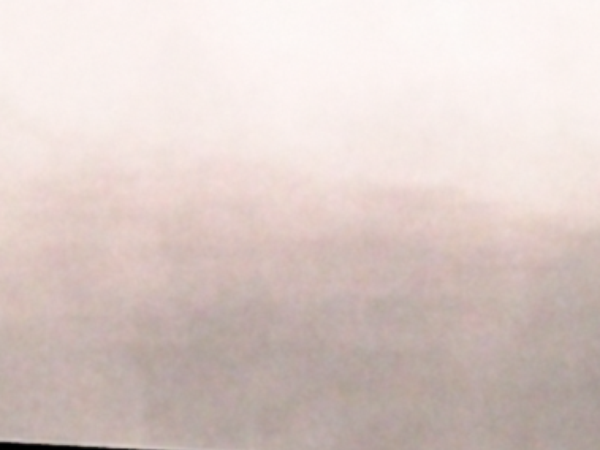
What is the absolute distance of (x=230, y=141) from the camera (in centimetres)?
7.0

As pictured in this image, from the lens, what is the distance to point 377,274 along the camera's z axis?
0.071 metres

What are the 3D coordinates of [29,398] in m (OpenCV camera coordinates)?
(-0.014, 0.009, 0.076)

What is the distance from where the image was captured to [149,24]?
6.8 centimetres

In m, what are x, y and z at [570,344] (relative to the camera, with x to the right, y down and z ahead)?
(0.014, 0.006, 0.072)

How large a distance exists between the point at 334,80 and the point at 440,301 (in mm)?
13

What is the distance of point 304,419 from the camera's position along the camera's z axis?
74 millimetres

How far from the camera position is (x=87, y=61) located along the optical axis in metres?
0.069

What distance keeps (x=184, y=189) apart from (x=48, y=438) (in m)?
0.016

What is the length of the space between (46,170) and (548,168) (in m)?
0.025

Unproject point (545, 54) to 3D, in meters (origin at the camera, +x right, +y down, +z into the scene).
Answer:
(0.012, -0.008, 0.067)

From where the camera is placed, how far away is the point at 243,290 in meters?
0.073

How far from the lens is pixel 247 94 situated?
6.9 cm

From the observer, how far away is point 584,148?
0.224ft

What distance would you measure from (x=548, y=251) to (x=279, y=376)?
0.050 feet

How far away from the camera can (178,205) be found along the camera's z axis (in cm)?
7.1
